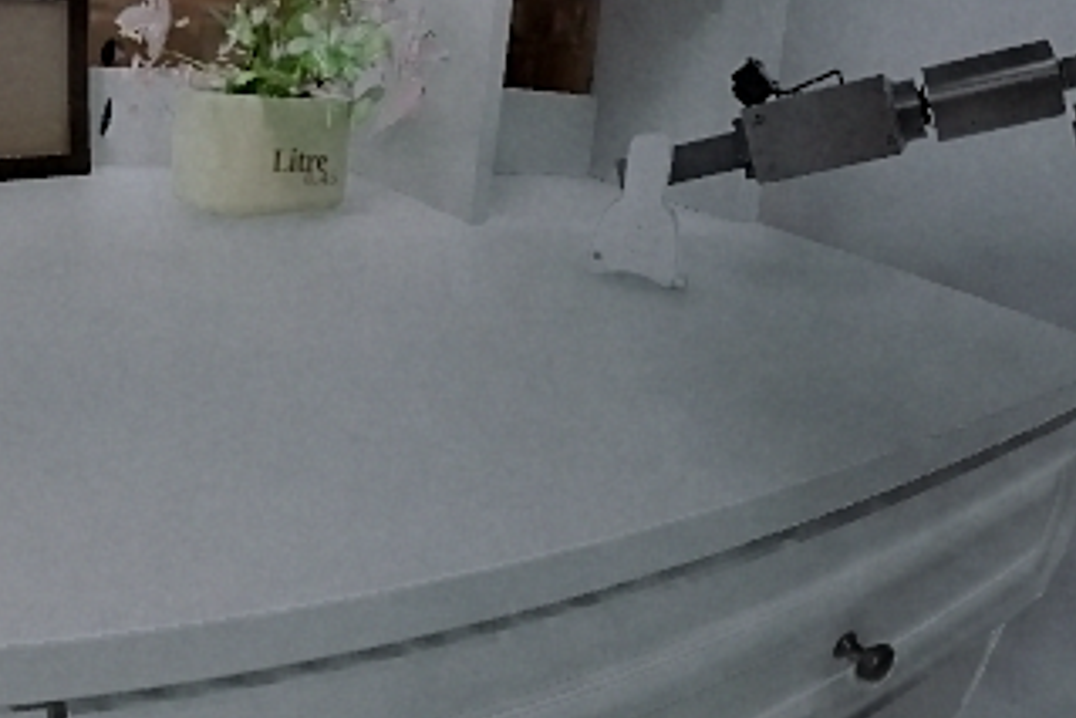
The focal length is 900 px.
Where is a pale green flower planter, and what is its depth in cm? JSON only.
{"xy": [241, 150], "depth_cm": 54.4}
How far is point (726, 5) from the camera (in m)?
0.736
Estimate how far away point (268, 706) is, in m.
0.197
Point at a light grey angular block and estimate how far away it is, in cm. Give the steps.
Location: (642, 224)
Endpoints: (637, 135), (637, 272)
Size in the image = 272 - 135 = 137 px
Physical size ≈ 7.8 cm
Depth = focal length * physical size / size in the image = 900 * 7.8 / 137 = 51.2 cm
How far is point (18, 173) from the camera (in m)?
0.613
